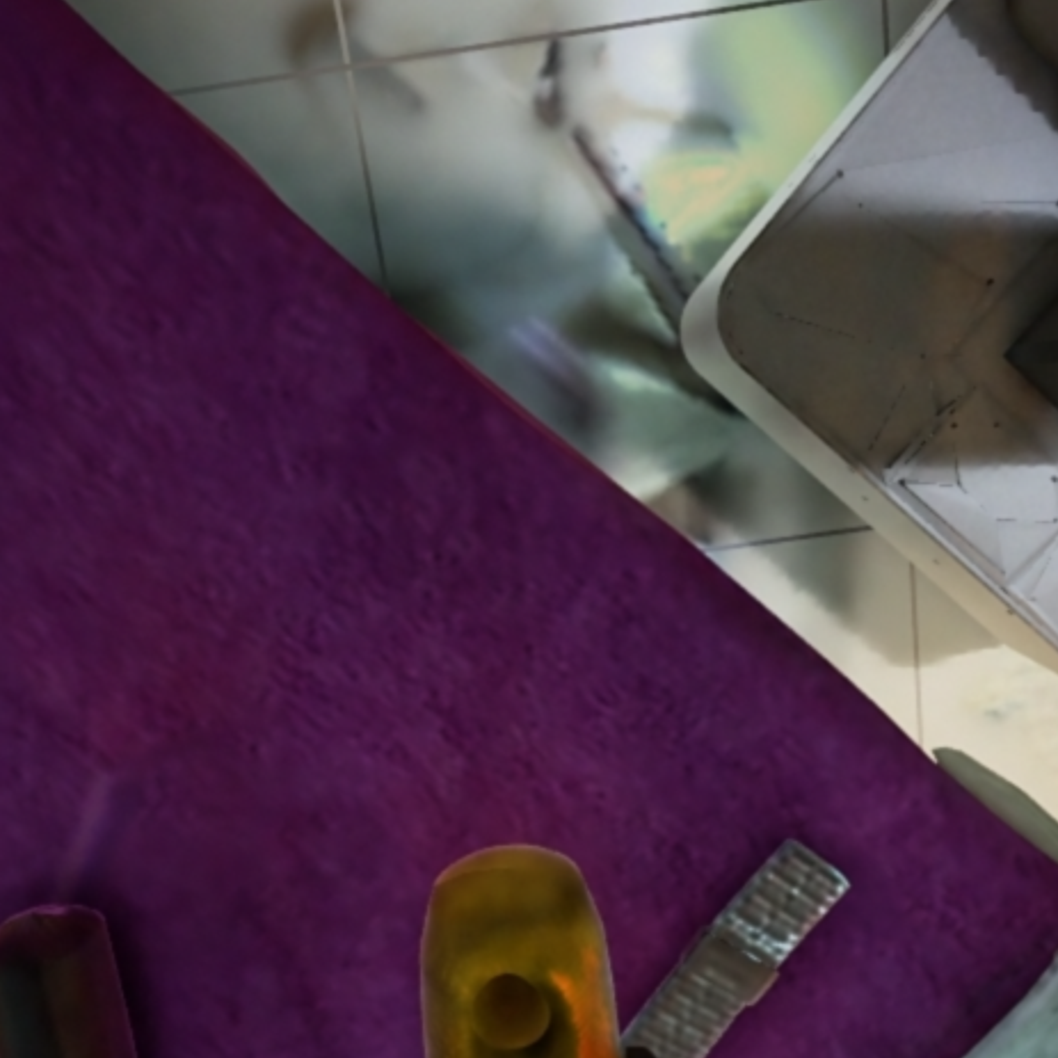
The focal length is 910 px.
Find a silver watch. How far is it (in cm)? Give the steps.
Location: (675, 1011)
Edge pixels: (692, 936), (761, 996)
Span in pixels = sqrt((761 - 692)^2 + (996 - 936)^2) = 91 px
Physical span: about 1.8 cm
Distance = focal length * physical span / span in pixels = 910 * 1.8 / 91 = 18.0 cm
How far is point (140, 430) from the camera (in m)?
0.151
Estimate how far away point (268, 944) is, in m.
0.174
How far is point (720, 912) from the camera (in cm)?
17.0
